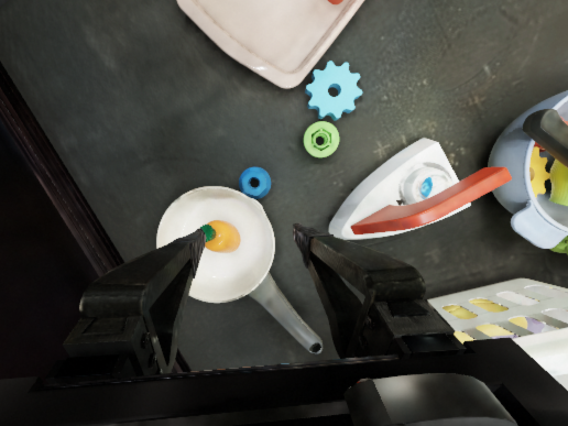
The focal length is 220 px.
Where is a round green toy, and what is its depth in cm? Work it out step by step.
Location: (328, 146)
Edge pixels: (321, 121), (321, 157)
Apparent size = 157 - 121 = 36 px
Real size ~ 3.4 cm
Depth = focal length * real size / apparent size = 220 * 3.4 / 36 = 20.8 cm
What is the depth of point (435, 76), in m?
0.213
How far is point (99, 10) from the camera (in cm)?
22.6
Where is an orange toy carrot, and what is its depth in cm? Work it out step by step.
Location: (217, 238)
Edge pixels: (220, 220), (220, 253)
Apparent size = 253 - 220 = 33 px
Real size ~ 3.3 cm
Depth = focal length * real size / apparent size = 220 * 3.3 / 33 = 22.0 cm
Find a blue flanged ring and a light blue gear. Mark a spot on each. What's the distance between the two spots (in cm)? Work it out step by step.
Blue flanged ring: pixel (262, 176), depth ~ 22.1 cm
Light blue gear: pixel (349, 84), depth ~ 21.0 cm
Gap across the image ~ 12.1 cm
Depth gap = 22.1 - 21.0 = 1.1 cm
Total distance = sqrt(gap across the image**2 + depth gap**2) = sqrt(12.1**2 + 1.1**2) = 12.1 cm
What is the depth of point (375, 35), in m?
0.213
